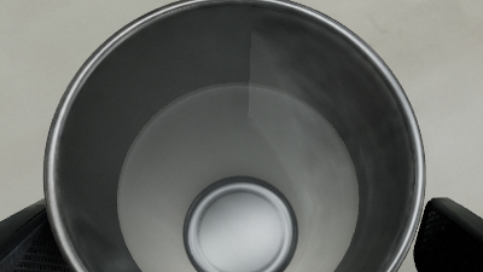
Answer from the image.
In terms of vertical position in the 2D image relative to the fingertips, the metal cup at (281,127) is further up.
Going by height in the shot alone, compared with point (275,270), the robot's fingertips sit higher.
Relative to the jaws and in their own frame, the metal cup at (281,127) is 0.9 centimetres to the right, 2.0 centimetres up and 2.7 centimetres forward.
